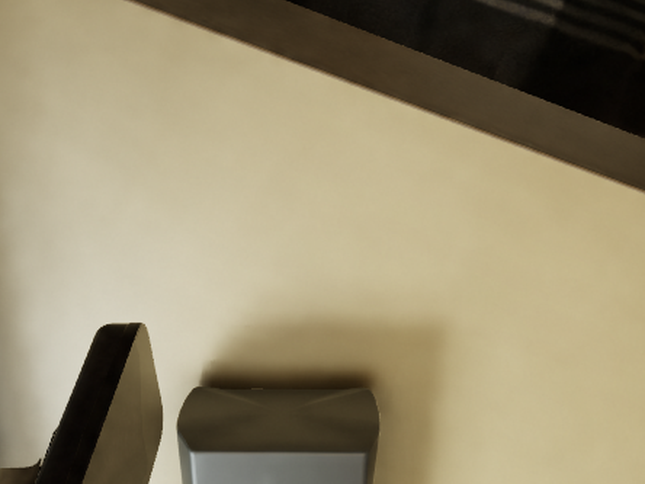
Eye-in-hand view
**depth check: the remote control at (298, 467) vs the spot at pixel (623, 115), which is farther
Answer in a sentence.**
The spot at pixel (623, 115) is the farther one.

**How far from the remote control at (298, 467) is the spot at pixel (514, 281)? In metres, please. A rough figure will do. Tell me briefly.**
Somewhere around 0.07 m.

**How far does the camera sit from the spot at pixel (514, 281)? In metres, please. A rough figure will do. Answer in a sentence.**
I'd say 0.25 m.

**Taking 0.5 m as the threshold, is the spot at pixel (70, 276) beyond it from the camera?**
No

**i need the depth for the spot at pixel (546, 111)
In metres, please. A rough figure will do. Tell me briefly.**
0.27 m or so.

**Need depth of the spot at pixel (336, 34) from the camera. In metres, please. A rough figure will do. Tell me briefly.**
Estimated at 0.26 m.

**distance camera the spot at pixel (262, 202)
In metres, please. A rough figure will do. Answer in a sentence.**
Its depth is about 0.24 m.

